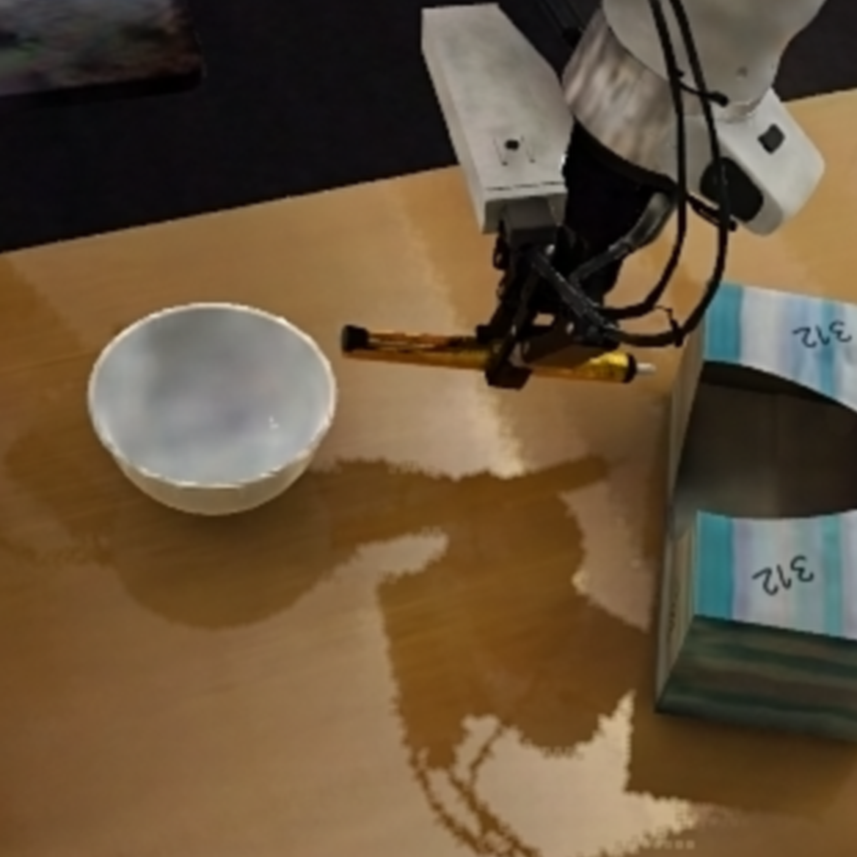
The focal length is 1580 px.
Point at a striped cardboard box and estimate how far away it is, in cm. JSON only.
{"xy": [847, 629], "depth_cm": 76.5}
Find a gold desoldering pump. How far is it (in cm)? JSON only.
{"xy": [475, 348], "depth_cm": 85.8}
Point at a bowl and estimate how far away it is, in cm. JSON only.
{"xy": [186, 414], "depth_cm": 88.4}
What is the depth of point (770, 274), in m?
1.047
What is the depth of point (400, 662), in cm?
82.7
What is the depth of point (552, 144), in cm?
70.1
